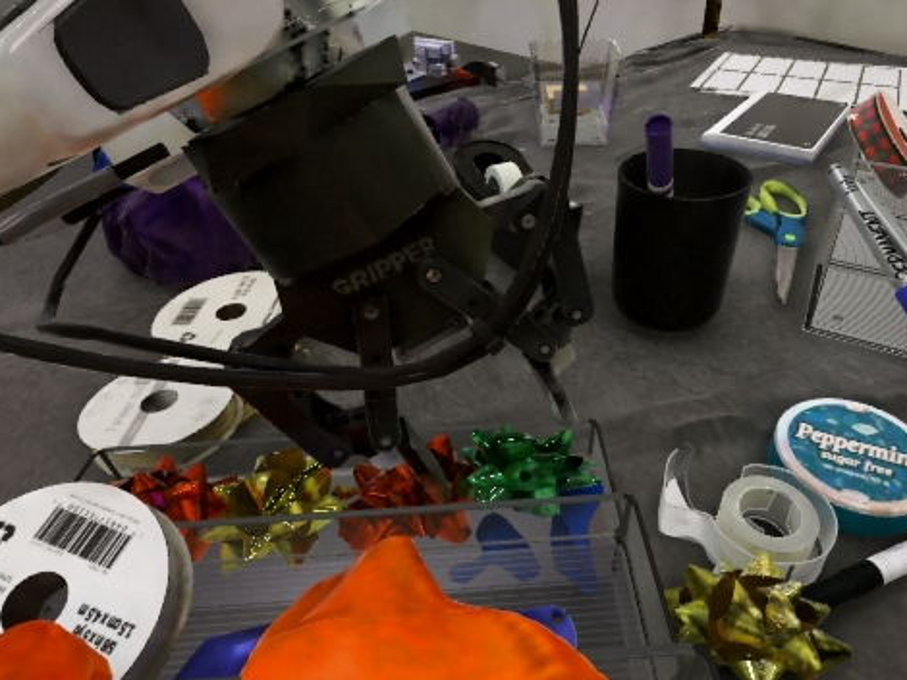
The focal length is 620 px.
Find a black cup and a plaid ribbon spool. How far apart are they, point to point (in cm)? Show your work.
Black cup: pixel (714, 190), depth ≈ 42.7 cm
Plaid ribbon spool: pixel (873, 132), depth ≈ 54.8 cm
Difference across the image ≈ 19.5 cm
Depth difference = 54.8 - 42.7 = 12.1 cm
Distance = √(difference across the image² + depth difference²) = √(19.5² + 12.1²) = 22.9 cm
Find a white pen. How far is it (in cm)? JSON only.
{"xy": [898, 565], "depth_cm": 27.6}
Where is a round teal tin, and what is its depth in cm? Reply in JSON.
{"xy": [879, 476], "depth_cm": 30.5}
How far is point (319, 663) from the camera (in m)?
0.133
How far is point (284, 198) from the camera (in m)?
0.184
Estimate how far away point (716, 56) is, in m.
1.041
